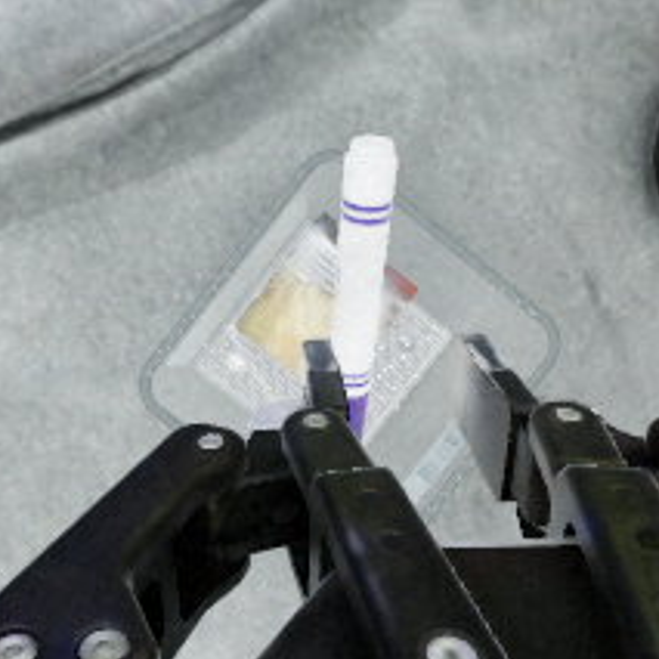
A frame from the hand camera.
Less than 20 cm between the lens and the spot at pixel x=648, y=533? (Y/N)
Y.
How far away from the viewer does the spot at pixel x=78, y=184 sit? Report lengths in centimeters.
Estimated at 28.2 cm.
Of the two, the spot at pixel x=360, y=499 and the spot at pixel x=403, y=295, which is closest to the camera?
the spot at pixel x=360, y=499
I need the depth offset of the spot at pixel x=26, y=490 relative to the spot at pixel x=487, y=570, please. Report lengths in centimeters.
Around 19.1 cm, I think.
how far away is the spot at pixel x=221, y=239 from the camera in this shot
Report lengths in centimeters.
It's 29.1 cm away.
